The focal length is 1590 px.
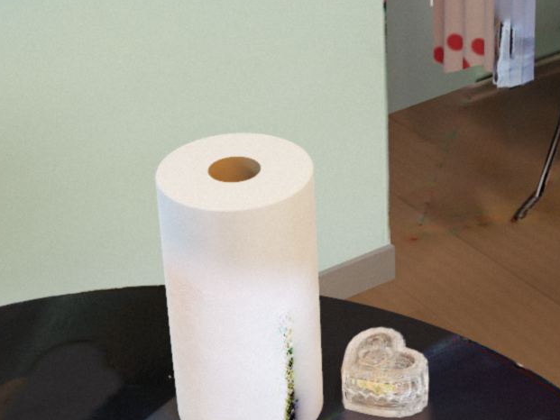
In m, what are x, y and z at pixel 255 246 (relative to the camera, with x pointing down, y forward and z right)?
(0.028, 1.220, -0.019)

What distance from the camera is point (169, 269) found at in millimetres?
1265

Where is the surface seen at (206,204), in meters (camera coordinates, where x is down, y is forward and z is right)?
(-0.004, 1.211, -0.056)

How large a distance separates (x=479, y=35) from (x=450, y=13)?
70 millimetres

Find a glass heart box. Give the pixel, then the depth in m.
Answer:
(358, 397), 1.338 m

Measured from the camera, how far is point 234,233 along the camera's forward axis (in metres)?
1.212

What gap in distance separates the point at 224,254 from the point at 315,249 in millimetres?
88

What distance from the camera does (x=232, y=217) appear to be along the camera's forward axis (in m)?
1.205

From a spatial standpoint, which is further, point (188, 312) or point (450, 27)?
point (450, 27)

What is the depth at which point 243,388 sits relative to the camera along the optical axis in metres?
1.282

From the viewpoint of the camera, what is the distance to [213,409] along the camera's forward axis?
129.9 centimetres

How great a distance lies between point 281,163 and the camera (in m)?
1.259

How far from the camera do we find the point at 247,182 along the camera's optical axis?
4.056 feet

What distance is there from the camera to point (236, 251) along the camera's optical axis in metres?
1.219

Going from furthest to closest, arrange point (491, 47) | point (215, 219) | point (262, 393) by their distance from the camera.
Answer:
point (491, 47), point (262, 393), point (215, 219)

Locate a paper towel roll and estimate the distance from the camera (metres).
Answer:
(252, 286), 1.236 metres

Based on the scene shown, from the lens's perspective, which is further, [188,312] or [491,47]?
[491,47]

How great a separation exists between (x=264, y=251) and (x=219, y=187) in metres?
0.061

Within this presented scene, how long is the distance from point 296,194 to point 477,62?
155.7cm
